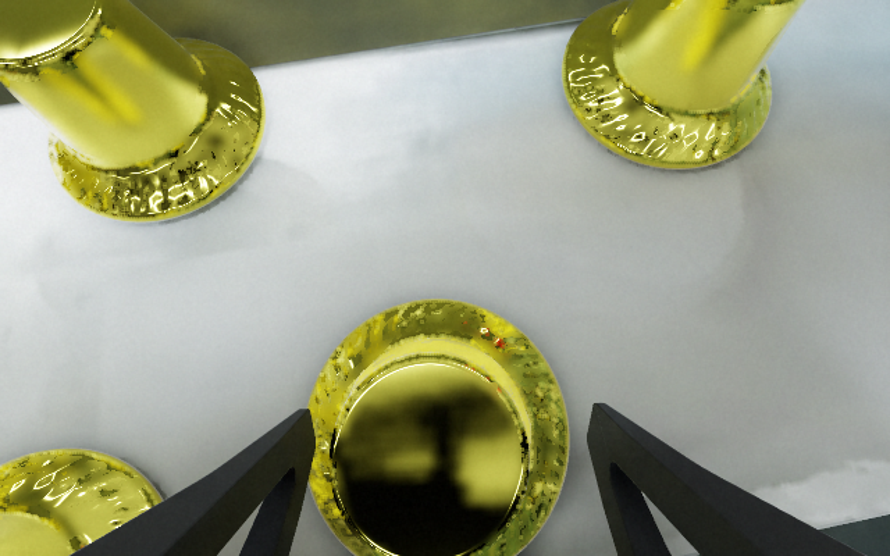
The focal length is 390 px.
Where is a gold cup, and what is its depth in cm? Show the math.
Pixel: (135, 95)
Opposite edges: (133, 5), (133, 222)
Size in pixels = 222 - 5 = 217 px
True size ≈ 8.6 cm
Depth = focal length * true size / size in pixels = 390 * 8.6 / 217 = 15.5 cm
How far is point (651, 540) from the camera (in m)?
0.085
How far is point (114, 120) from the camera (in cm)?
14.8
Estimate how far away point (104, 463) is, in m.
0.147
